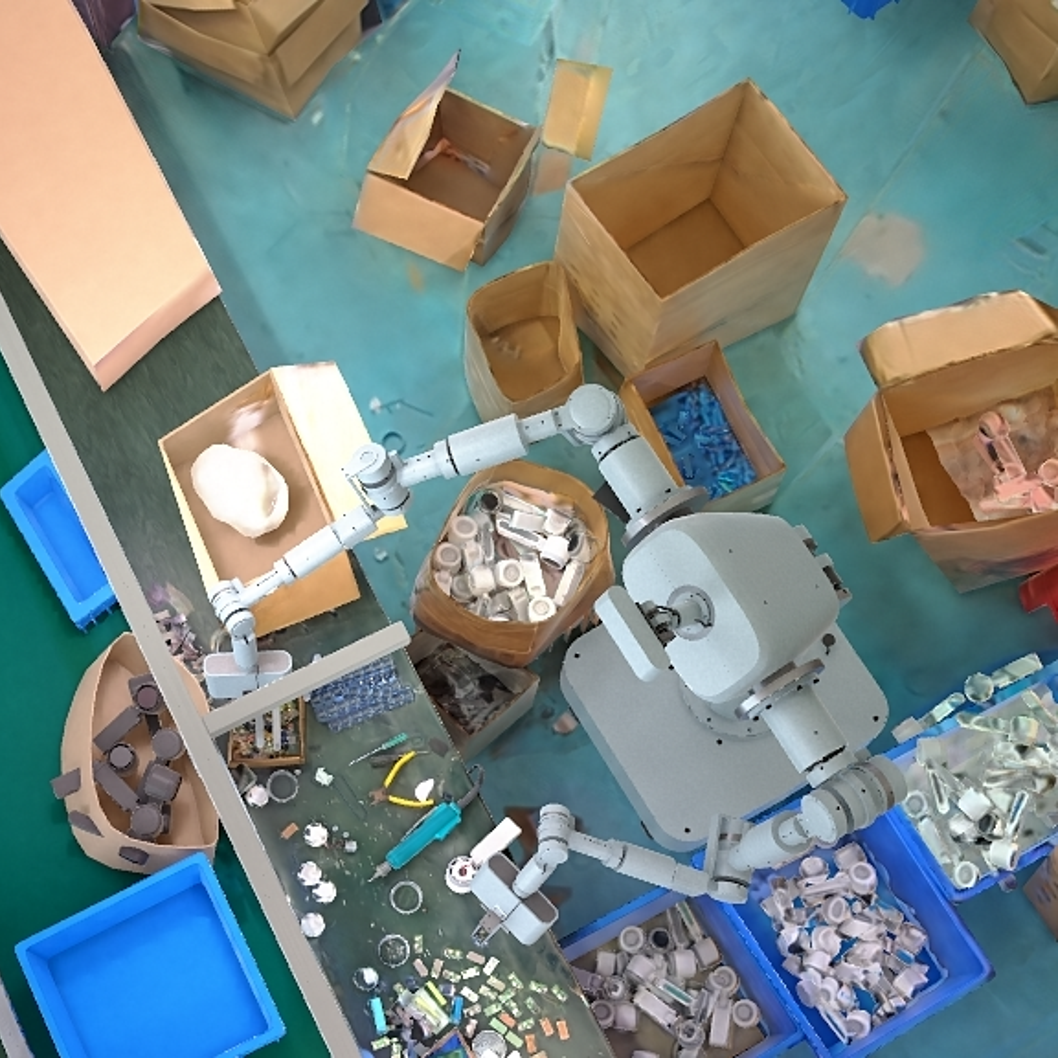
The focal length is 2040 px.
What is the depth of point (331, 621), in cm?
397.5
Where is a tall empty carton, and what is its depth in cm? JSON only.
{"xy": [656, 278], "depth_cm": 498.0}
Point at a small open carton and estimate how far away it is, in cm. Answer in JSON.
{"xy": [450, 208], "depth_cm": 483.6}
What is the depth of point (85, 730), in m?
3.816
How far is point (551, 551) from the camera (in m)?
4.339
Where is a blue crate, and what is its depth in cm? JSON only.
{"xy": [157, 979], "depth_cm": 378.4}
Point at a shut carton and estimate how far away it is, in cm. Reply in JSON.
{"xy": [41, 78], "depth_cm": 421.7}
